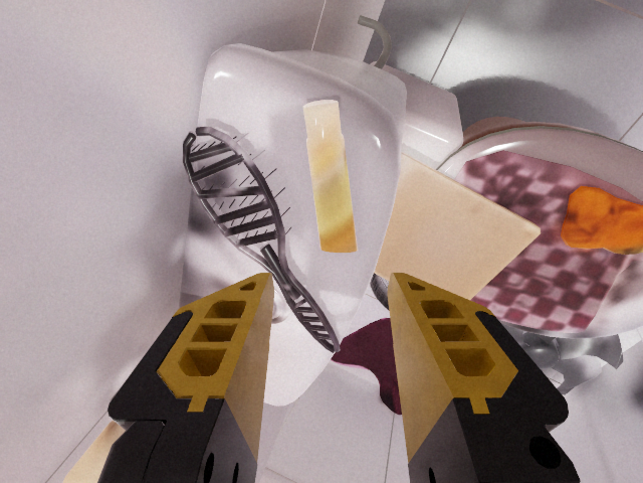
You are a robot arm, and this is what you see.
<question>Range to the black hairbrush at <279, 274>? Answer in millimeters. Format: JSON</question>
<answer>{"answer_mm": 274}</answer>
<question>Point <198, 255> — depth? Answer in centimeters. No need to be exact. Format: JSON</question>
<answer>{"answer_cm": 32}</answer>
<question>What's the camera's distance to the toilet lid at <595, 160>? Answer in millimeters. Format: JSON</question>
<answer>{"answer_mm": 487}</answer>
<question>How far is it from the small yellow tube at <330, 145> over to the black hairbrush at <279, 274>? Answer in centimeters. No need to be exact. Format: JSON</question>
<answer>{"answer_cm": 11}</answer>
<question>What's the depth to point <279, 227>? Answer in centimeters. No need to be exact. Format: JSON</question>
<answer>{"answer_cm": 25}</answer>
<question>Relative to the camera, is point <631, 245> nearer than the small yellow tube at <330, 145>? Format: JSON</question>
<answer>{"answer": false}</answer>
